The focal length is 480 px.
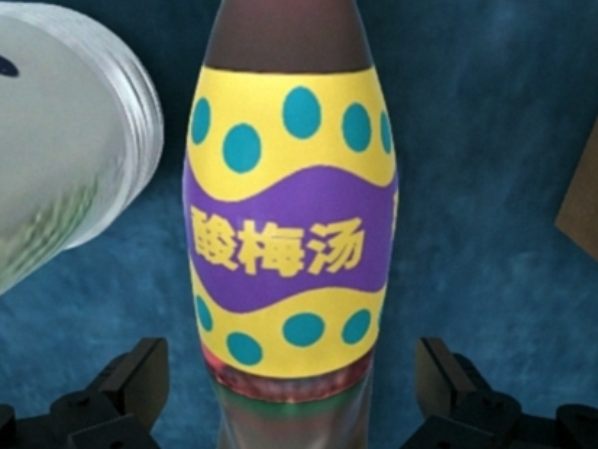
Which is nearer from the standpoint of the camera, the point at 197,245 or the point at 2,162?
the point at 2,162

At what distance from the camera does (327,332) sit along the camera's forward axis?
13.2cm

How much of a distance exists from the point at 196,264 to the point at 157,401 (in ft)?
0.151

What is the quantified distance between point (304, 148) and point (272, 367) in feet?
0.204

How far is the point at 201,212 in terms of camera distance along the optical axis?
0.123 metres

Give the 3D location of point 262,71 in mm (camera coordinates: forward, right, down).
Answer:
(111, -8, -35)

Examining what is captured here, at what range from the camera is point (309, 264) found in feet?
0.396

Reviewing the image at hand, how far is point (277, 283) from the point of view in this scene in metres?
0.123

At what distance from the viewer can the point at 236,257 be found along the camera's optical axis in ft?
0.402

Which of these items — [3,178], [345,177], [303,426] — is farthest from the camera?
[303,426]

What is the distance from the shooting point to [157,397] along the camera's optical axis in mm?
148

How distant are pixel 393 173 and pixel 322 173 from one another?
2.7 centimetres

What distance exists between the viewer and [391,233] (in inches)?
5.43

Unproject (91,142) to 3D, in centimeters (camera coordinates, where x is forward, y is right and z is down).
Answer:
(12.6, -5.4, -2.1)

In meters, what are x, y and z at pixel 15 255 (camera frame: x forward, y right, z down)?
(0.102, -0.059, 0.006)

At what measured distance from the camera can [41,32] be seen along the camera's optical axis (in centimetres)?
13.0

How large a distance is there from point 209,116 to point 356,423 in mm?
121

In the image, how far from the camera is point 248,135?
0.372 feet

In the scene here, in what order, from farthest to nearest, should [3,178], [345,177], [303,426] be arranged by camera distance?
[303,426] > [345,177] > [3,178]

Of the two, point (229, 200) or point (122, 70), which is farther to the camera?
point (122, 70)

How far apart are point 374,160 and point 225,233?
42 mm

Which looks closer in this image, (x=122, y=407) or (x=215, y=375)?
(x=122, y=407)

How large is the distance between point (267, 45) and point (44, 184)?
0.058 m
